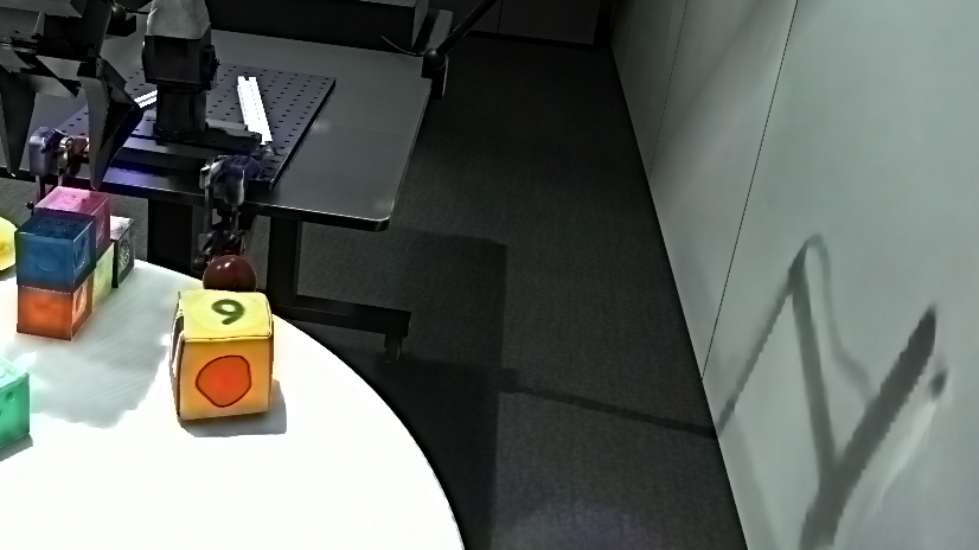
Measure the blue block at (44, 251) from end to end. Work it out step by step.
Actual size: about 7.6 cm
Edge pixels: (14, 251), (95, 251)
Apparent size = 95 - 14 = 81 px
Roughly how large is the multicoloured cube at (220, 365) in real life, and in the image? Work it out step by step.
Actual size: about 10.8 cm
Edge pixels: (218, 417), (224, 290)
Apparent size = sqrt((224 - 218)^2 + (417 - 290)^2) = 127 px
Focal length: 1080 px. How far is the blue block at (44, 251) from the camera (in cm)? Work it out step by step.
Distance from the camera = focal length * actual size / apparent size = 1080 * 7.6 / 81 = 101.3 cm
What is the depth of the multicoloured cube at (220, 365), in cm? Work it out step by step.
Distance from the camera = focal length * actual size / apparent size = 1080 * 10.8 / 127 = 91.8 cm
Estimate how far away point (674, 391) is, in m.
2.37
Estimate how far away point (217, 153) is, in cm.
131.8
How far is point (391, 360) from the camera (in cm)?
237.3
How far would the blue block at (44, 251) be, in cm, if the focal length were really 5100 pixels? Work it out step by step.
Distance from the camera = focal length * actual size / apparent size = 5100 * 7.6 / 81 = 478.5 cm
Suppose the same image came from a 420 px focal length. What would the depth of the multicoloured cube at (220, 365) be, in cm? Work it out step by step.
Distance from the camera = focal length * actual size / apparent size = 420 * 10.8 / 127 = 35.7 cm
